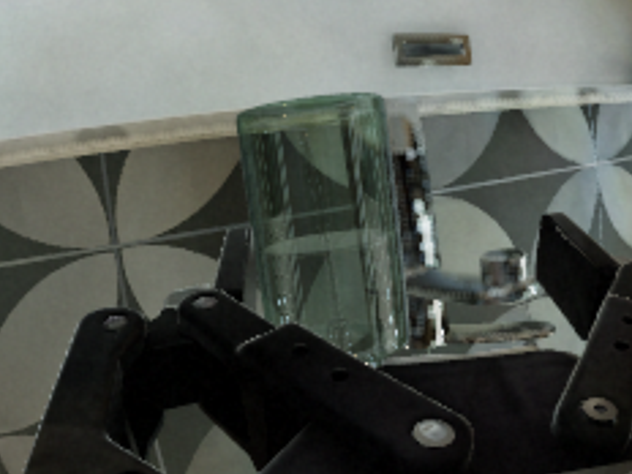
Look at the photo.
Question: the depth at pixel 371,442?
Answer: 7.3 cm.

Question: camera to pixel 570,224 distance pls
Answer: 14.6 cm.

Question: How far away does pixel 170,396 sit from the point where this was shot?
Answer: 11.3 cm.

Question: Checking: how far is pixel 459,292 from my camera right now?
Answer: 27.0 cm.

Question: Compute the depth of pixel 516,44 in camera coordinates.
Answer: 30.0 cm.

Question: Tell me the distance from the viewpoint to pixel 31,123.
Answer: 20.7 cm.

